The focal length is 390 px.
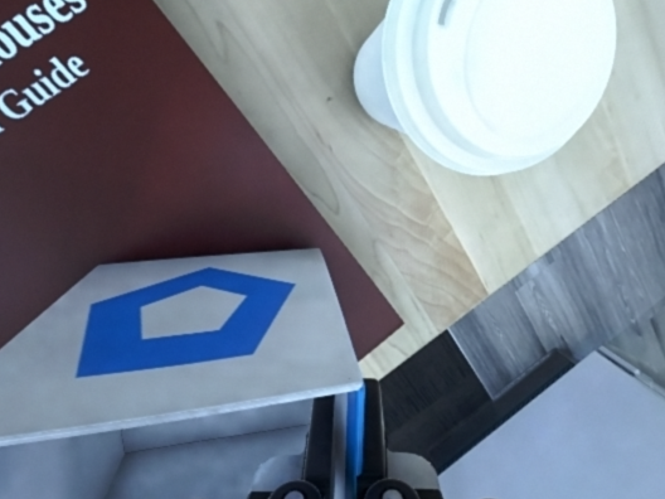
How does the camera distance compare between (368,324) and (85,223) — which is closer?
(85,223)

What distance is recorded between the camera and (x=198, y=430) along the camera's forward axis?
195 millimetres

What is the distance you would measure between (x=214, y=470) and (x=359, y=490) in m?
0.106

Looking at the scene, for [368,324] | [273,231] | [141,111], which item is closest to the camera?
[141,111]

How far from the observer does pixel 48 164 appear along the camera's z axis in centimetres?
14.9

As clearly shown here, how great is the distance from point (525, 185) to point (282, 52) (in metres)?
0.170

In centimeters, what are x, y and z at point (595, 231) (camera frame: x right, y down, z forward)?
(96.8, -7.6, 136.8)

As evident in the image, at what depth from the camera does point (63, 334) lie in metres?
0.116

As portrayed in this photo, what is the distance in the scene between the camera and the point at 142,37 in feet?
0.462

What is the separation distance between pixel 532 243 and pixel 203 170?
0.213 m

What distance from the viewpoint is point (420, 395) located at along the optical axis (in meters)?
1.434

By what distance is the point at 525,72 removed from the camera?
0.109 metres

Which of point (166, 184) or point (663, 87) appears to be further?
point (663, 87)

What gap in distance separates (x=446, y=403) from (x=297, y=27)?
1514 millimetres

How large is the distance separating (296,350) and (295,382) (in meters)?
0.012

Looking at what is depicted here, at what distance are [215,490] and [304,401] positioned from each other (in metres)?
0.048

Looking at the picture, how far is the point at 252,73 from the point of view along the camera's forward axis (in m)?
0.186

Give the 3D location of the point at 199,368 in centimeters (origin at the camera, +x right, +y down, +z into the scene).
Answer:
(-3.1, 2.7, 9.9)

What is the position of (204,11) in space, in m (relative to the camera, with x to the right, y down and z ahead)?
(-0.060, -0.113, 0.172)

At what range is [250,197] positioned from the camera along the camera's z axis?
0.556 ft

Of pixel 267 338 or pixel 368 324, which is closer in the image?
pixel 267 338

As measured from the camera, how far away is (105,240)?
16.3 cm

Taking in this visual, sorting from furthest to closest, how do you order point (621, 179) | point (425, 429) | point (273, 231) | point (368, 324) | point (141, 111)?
1. point (425, 429)
2. point (621, 179)
3. point (368, 324)
4. point (273, 231)
5. point (141, 111)
